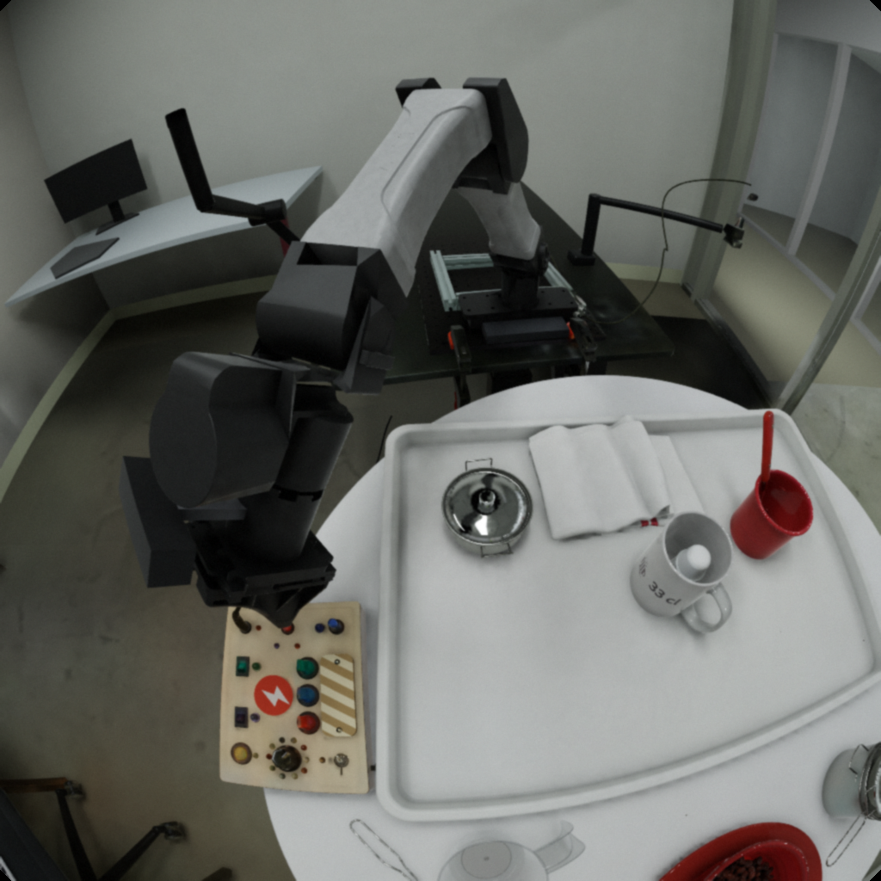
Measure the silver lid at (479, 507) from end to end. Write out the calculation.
True span ≈ 9.3 cm
Edge pixels: (443, 507), (529, 507)
Apparent span = 529 − 443 = 86 px
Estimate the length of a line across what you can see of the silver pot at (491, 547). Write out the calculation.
True span ≈ 10.1 cm
Edge pixels: (461, 546), (513, 474)
Apparent span = √((513 − 461)² + (546 − 474)²) = 89 px
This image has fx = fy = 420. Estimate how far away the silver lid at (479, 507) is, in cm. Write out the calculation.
Distance from the camera = focal length × true span / apparent span = 420 × 9.3 / 86 = 45.4 cm
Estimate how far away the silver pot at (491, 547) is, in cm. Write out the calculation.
Distance from the camera = focal length × true span / apparent span = 420 × 10.1 / 89 = 47.7 cm
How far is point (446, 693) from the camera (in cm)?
35.9
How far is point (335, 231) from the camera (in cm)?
22.6
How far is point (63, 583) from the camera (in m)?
1.13
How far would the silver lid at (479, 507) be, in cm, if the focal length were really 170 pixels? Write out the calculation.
Distance from the camera = focal length × true span / apparent span = 170 × 9.3 / 86 = 18.4 cm
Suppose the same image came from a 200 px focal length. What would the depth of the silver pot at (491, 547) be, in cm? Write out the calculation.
Distance from the camera = focal length × true span / apparent span = 200 × 10.1 / 89 = 22.7 cm
